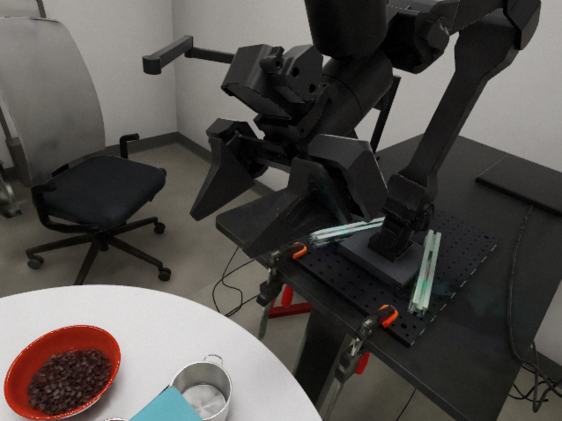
The red bowl near (40, 350) lies at roughly 21 inches from the camera.
The depth of pixel (105, 273) minus the depth of the laptop near (533, 186) comes out to 23 inches.
The camera sees the beans near (78, 370) at a depth of 21 inches.
